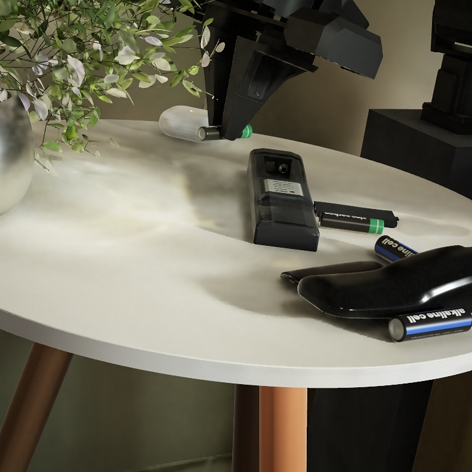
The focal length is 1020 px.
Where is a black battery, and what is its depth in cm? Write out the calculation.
Location: (206, 131)
Opposite edges: (197, 134), (221, 132)
Size in pixels = sqrt((221 - 197)^2 + (134 - 132)^2) = 24 px
Real size ≈ 1.7 cm
Distance from the camera = focal length * real size / size in pixels = 1020 * 1.7 / 24 = 72.2 cm
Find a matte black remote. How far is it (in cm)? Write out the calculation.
Location: (271, 185)
Opposite edges: (250, 203), (311, 197)
Size in pixels = sqrt((311 - 250)^2 + (203 - 197)^2) = 61 px
Real size ≈ 4.2 cm
Distance from the camera = focal length * real size / size in pixels = 1020 * 4.2 / 61 = 70.2 cm
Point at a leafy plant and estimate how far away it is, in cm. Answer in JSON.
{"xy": [62, 47], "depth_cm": 59.1}
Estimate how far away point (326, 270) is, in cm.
59.7
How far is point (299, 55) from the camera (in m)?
0.692
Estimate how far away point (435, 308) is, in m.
0.565
